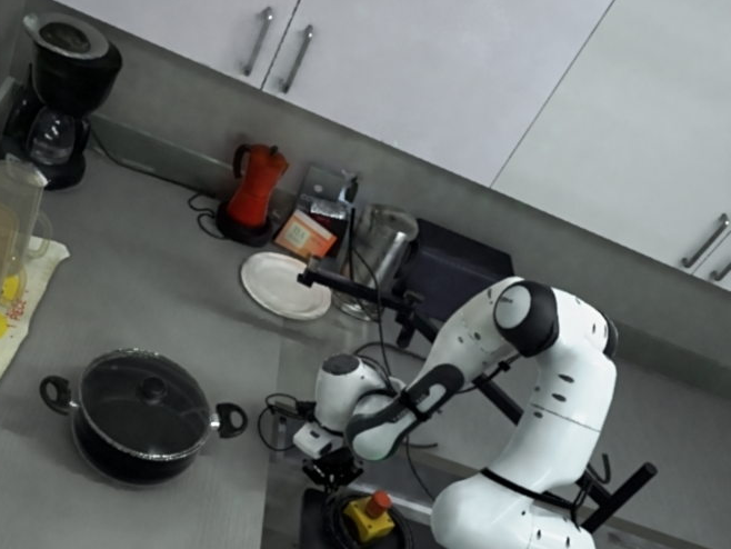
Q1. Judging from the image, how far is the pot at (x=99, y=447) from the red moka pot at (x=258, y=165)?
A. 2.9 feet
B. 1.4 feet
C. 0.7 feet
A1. A. 2.9 feet

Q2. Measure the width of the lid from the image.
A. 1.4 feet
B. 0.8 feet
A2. B. 0.8 feet

